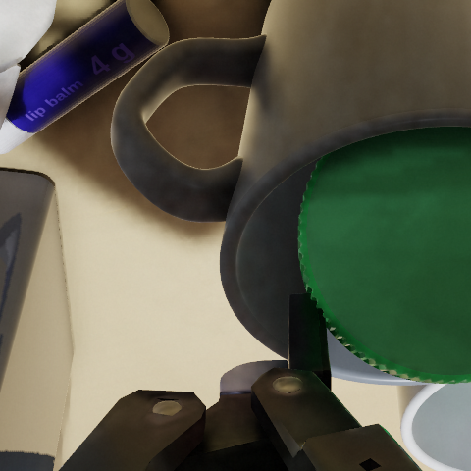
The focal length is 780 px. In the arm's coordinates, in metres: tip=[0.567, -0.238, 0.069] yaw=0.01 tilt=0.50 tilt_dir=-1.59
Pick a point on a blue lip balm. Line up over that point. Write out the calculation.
Blue lip balm: at (58, 71)
Spot straight below the gripper: (399, 87)
Gap right in the picture ~ -0.096 m
Gap up in the picture ~ 0.011 m
Picture right, in the arm's axes = (cos(yaw), sin(yaw)) = (cos(0.01), sin(0.01)) = (1.000, 0.010)
Picture up, in the arm's axes = (-sin(yaw), cos(yaw)) = (-0.010, 1.000)
Move = gap right * picture right + gap up * picture up = -0.096 * (1.000, 0.010) + 0.011 * (-0.010, 1.000) = (-0.096, 0.010) m
New position = tip + move = (0.567, -0.238) + (-0.096, 0.010) = (0.471, -0.228) m
Length of the move = sqrt((-0.096)**2 + 0.010**2) = 0.097 m
Already lined up (within 0.02 m)? 0.097 >= 0.02, so no
